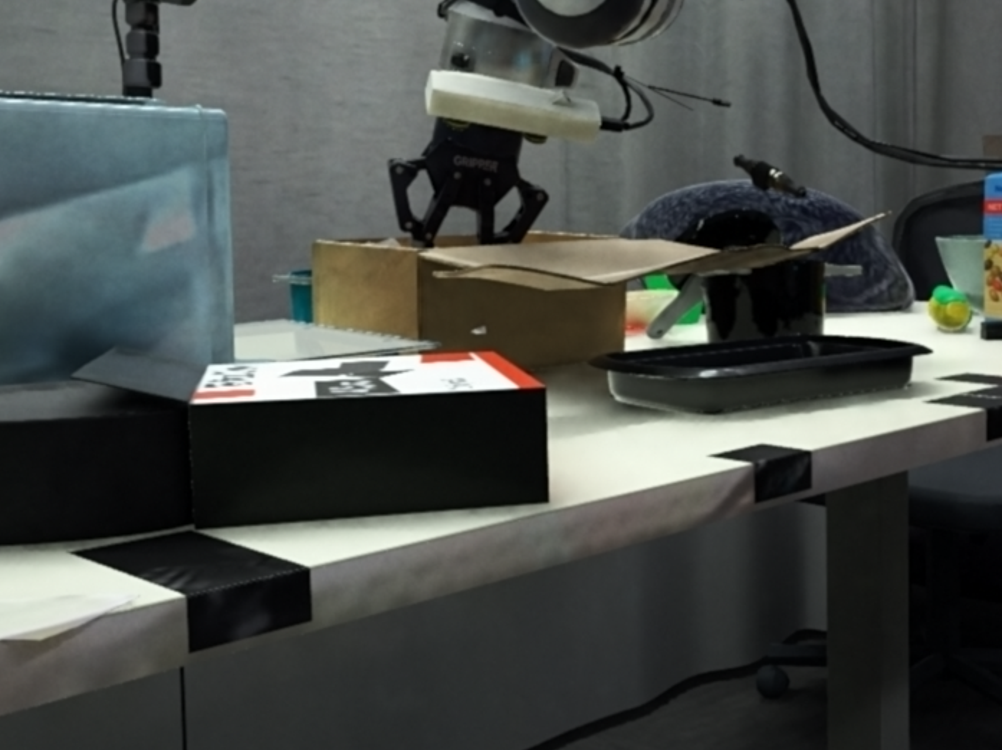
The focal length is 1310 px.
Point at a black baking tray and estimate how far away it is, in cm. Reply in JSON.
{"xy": [754, 374], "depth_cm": 86.2}
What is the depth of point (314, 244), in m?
1.148
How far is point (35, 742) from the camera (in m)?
1.606
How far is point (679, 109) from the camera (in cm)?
237.0
